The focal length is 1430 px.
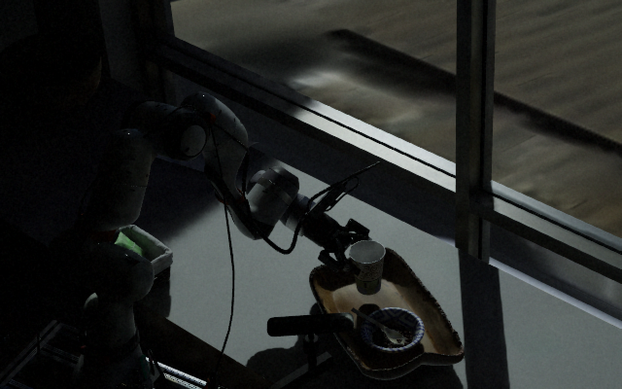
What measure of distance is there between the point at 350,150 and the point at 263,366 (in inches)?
32.50

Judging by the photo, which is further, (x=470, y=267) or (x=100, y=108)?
(x=100, y=108)

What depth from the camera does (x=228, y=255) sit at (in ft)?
12.15

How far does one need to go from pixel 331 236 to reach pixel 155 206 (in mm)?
636

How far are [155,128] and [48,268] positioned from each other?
3.010 ft

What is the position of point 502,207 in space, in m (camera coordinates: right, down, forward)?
(0.497, 0.034, 3.705)

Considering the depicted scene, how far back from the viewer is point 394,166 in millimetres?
3882

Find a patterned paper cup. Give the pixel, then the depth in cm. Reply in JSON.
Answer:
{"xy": [371, 277], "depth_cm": 343.2}

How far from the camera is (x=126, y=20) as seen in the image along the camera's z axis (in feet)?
14.30

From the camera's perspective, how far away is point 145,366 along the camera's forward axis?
10.659 feet

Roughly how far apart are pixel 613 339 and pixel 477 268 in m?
0.40

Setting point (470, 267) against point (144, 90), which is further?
point (144, 90)

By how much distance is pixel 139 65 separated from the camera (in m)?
4.48

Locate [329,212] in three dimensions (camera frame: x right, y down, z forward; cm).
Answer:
(5.1, 4.8, 381.7)

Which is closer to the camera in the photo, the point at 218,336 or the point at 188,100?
the point at 188,100

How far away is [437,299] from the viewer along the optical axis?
3.53 meters

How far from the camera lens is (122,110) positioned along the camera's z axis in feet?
13.94

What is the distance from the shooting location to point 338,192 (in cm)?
343.5

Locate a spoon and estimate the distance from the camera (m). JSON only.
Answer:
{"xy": [394, 334], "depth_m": 3.399}
